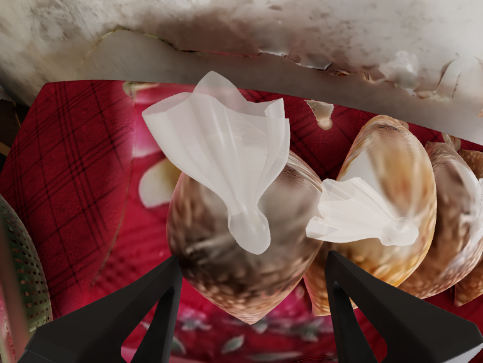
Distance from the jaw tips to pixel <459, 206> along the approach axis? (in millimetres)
7 mm
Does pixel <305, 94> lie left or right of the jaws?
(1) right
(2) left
(1)
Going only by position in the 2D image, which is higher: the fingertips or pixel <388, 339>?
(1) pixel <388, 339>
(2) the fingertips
(2)
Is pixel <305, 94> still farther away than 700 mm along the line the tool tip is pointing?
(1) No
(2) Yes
(1)
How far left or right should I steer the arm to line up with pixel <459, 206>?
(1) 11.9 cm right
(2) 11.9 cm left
(1)
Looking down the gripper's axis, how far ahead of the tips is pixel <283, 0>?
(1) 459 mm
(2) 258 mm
(2)
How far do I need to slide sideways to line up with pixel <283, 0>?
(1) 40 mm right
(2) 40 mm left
(1)
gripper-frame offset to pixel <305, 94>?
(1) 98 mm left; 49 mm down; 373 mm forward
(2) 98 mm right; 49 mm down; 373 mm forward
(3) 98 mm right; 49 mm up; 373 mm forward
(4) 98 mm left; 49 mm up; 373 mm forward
(3)
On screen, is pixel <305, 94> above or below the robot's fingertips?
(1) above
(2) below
(1)
